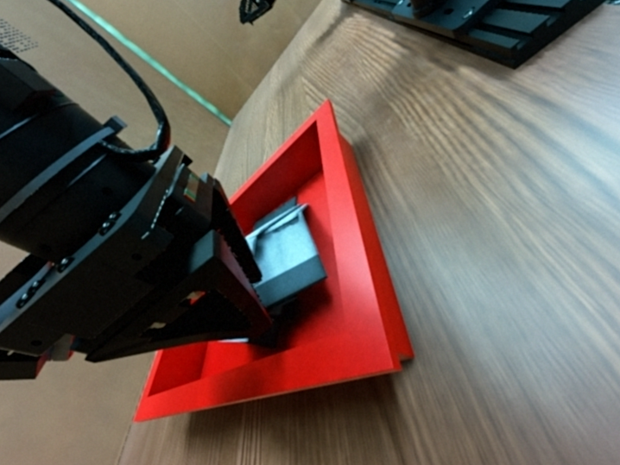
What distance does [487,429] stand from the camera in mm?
114

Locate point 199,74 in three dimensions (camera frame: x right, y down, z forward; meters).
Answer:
(-0.549, -0.791, 1.190)

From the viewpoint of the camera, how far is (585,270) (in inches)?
4.51

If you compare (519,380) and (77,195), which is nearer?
(77,195)

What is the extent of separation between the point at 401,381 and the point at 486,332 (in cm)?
6.1

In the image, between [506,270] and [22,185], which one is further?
[506,270]

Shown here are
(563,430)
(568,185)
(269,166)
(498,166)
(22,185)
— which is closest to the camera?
(22,185)

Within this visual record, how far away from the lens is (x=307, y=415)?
0.620ft

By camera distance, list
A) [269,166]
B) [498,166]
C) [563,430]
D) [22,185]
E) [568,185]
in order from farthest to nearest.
1. [269,166]
2. [498,166]
3. [568,185]
4. [563,430]
5. [22,185]

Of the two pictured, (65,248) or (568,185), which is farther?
(568,185)

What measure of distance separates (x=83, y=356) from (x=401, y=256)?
1.979 feet

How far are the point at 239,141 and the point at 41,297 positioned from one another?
0.950 meters

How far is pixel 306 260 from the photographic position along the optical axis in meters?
0.211

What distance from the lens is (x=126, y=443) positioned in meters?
0.418

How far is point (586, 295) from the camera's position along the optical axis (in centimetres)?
11.1

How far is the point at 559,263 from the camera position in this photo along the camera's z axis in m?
0.123

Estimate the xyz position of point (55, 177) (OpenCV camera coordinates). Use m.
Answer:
(-0.083, -0.018, 0.078)

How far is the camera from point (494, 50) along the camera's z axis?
0.677ft

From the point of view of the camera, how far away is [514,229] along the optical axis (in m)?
0.144

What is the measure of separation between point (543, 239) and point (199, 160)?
3.551ft

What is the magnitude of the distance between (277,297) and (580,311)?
0.186 metres

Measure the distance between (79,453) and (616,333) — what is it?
667 millimetres

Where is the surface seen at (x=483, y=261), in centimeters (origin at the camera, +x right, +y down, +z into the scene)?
(11.4, 1.9, 14.8)
